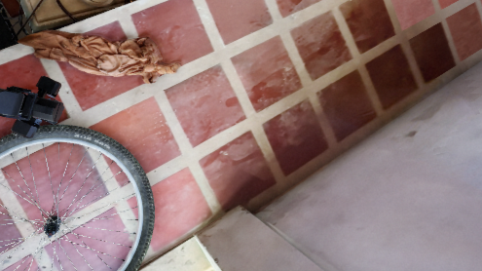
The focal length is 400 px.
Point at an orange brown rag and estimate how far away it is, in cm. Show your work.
Location: (80, 45)
Edges: (95, 73), (102, 36)
Size in the image = √((102 - 95)² + (73 - 36)²) = 38 px
Actual size ≈ 13.3 cm
Depth = focal length × actual size / size in the image = 400 × 13.3 / 38 = 140.0 cm
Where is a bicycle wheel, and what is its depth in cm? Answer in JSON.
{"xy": [3, 144], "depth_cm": 122.6}
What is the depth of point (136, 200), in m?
1.424
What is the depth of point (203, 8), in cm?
153.9
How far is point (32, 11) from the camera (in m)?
1.551
